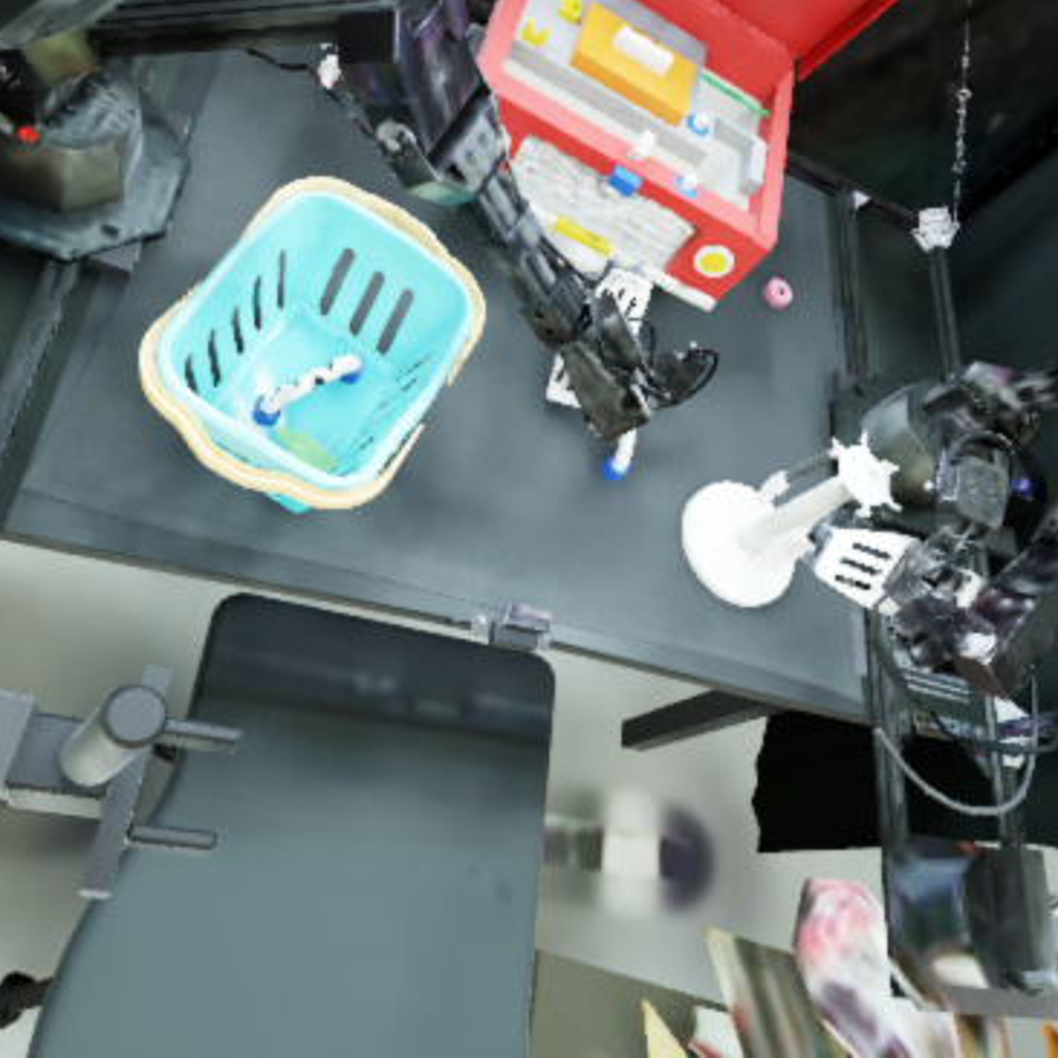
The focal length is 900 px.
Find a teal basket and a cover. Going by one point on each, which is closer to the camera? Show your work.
Teal basket: pixel (374, 232), depth ~ 76.1 cm
Cover: pixel (599, 50), depth ~ 84.4 cm
Comparison: 76.1 < 84.4
Closer to the camera: teal basket
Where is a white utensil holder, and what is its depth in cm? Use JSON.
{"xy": [715, 518], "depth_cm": 94.6}
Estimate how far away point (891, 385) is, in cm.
113.4
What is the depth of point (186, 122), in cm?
83.2
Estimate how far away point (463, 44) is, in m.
0.593
